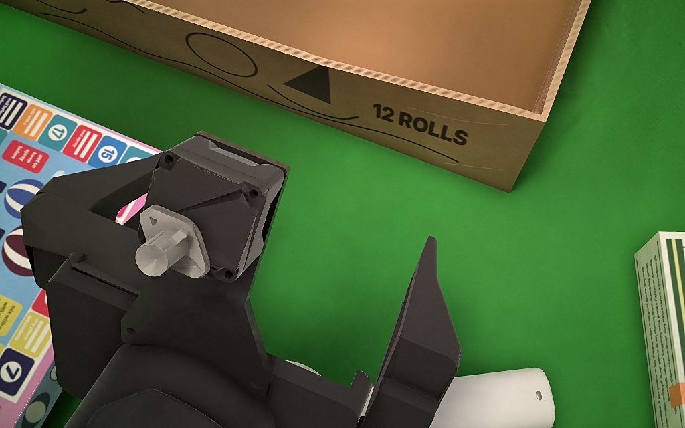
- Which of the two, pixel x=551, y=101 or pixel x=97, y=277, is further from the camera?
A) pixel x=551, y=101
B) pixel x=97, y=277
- A
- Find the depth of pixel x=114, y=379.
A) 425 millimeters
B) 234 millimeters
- B
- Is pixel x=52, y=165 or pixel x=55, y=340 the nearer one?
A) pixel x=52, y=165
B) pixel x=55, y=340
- B
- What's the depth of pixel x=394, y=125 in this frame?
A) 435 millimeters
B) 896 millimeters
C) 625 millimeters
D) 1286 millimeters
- A
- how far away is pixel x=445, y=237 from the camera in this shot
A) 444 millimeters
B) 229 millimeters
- A
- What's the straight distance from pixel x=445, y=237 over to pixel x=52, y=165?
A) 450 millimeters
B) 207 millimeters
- B
